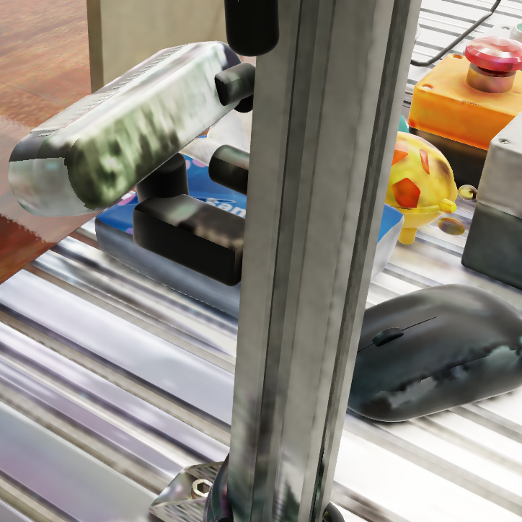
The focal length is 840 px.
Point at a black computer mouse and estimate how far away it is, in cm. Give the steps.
Pixel: (471, 342)
Edges: (421, 289), (453, 408)
Size in pixels = sqrt((453 - 421)^2 + (408 - 289)^2) = 123 px
True size ≈ 6.0 cm
Depth = focal length * true size / size in pixels = 840 * 6.0 / 123 = 41.0 cm
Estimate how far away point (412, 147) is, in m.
0.490
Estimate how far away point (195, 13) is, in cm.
60.2
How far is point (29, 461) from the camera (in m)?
0.372
